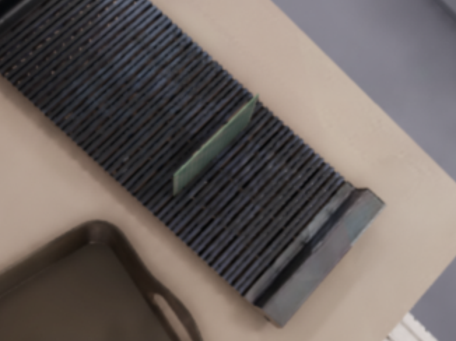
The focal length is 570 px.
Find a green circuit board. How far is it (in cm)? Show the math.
Pixel: (225, 137)
Endpoints: (173, 185), (255, 105)
Size in the image = √((255 - 173)² + (185 - 105)²) = 115 px
Actual size ≈ 12.4 cm
Distance = focal length × actual size / size in the image = 570 × 12.4 / 115 = 61.5 cm
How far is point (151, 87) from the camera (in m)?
0.64
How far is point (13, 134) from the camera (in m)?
0.62
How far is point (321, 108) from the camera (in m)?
0.70
